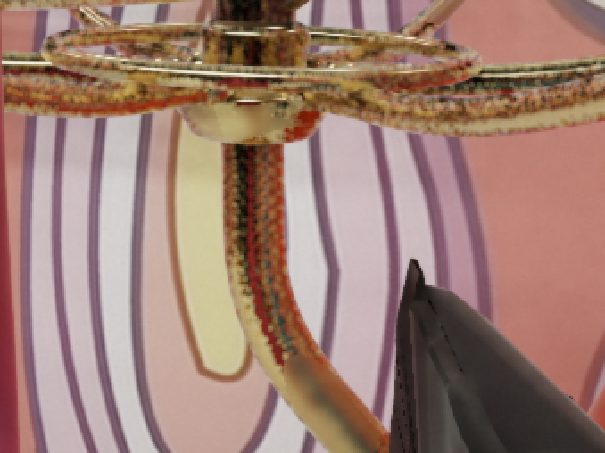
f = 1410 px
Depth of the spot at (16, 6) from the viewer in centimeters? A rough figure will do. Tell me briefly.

6 cm or so.

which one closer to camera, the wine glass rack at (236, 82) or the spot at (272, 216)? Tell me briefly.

Going with the wine glass rack at (236, 82).

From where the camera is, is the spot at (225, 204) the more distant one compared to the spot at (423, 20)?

No

